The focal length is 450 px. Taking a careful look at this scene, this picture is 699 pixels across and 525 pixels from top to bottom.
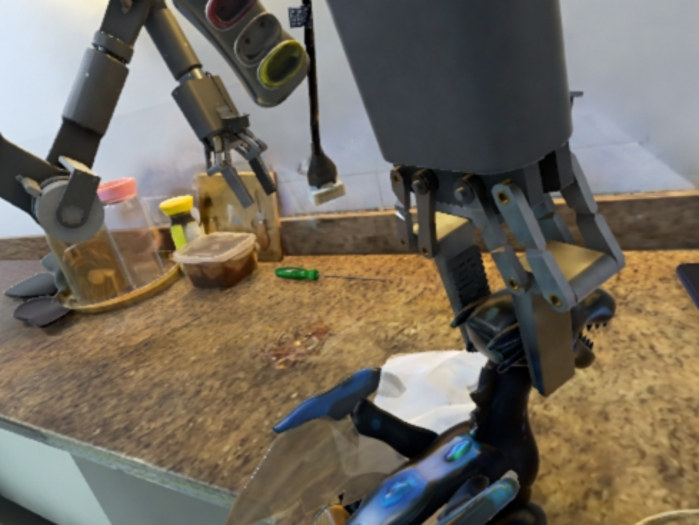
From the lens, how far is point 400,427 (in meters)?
0.257

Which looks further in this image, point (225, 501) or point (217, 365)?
point (217, 365)

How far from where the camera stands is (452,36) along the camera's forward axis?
139 mm

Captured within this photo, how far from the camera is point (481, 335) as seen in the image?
0.233 m

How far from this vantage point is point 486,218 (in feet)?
0.588

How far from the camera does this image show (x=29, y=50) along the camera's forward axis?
95.1cm

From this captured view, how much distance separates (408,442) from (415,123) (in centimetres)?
17.6

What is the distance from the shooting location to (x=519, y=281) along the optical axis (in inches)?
7.21

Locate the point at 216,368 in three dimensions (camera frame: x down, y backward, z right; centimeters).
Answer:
(13.7, -56.4, -17.3)

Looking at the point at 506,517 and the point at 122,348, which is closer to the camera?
the point at 506,517

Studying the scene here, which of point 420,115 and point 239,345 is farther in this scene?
point 239,345

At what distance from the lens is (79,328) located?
0.763m

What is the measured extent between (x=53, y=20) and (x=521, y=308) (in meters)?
1.105

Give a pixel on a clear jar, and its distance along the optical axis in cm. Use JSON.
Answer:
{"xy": [129, 245], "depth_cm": 81.1}

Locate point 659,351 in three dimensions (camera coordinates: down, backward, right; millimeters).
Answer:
(85, -452, 295)

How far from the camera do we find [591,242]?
180 millimetres

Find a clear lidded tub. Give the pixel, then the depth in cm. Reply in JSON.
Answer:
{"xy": [222, 281], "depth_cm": 77.5}

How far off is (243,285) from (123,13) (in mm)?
451

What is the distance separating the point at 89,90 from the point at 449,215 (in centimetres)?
57.0
